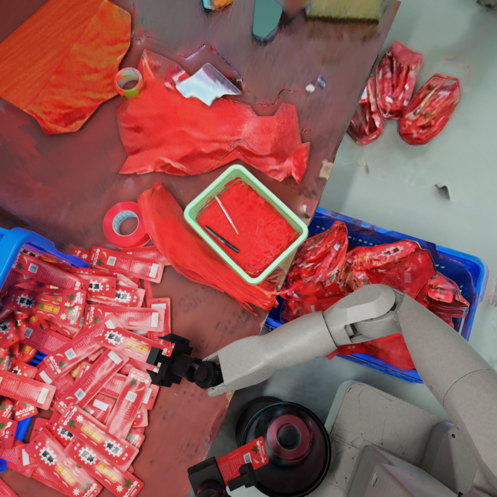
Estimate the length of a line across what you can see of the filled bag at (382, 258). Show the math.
Actual size ~ 24.3 cm
Endpoints: (353, 249), (432, 275)
Size in the image = sqrt((432 - 353)**2 + (275 - 249)**2) = 83 px
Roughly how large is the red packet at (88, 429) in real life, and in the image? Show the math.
Actual size ~ 23.4 cm
Endpoints: (64, 412), (132, 461)
Size in the image = sqrt((132 - 64)**2 + (461 - 412)**2) = 84 px
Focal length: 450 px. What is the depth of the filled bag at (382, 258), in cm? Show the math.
Distance = focal length * actual size / size in the image = 450 * 24.3 / 83 = 131.7 cm
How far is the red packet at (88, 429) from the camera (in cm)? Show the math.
Distance = focal length * actual size / size in the image = 450 * 23.4 / 84 = 125.4 cm
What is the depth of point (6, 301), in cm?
130.1
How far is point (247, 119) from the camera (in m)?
1.465
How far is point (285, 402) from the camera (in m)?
1.274
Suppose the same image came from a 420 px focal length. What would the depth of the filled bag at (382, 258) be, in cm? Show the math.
Distance = focal length * actual size / size in the image = 420 * 24.3 / 83 = 123.0 cm
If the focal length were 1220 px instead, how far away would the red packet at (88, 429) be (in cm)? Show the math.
Distance = focal length * actual size / size in the image = 1220 * 23.4 / 84 = 339.9 cm
